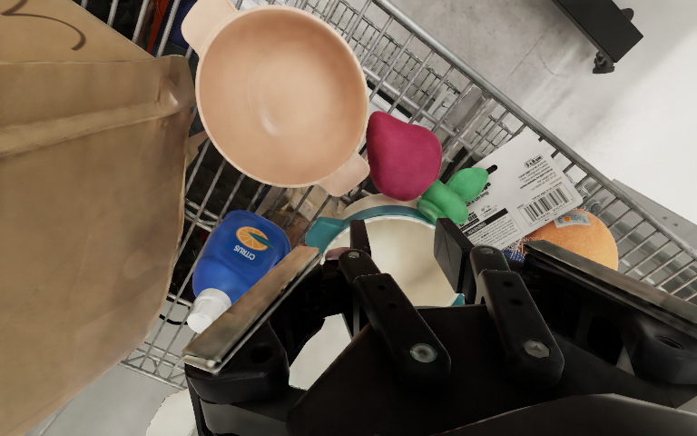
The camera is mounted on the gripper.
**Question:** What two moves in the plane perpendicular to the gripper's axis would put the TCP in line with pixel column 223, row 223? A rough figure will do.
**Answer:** The sideways and vertical offset from the gripper's axis to pixel column 223, row 223 is 13 cm to the left and 4 cm down.

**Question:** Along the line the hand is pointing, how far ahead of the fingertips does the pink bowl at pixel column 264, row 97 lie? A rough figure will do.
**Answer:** Approx. 14 cm.

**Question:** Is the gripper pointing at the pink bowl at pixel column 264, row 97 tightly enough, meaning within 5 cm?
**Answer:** nope

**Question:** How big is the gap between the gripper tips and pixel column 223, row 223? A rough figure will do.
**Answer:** Around 18 cm, I'd say.

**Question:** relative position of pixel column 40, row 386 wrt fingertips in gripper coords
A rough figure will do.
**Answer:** To get to pixel column 40, row 386: 29 cm to the left, 16 cm down and 6 cm forward.

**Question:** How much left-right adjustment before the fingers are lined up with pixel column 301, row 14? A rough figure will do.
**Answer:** It comes to 5 cm to the left.

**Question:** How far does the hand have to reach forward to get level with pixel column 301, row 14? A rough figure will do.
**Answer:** Around 7 cm forward.

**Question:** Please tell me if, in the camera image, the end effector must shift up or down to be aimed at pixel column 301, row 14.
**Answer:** Looks like up.

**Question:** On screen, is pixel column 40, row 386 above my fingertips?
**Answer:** Nope.

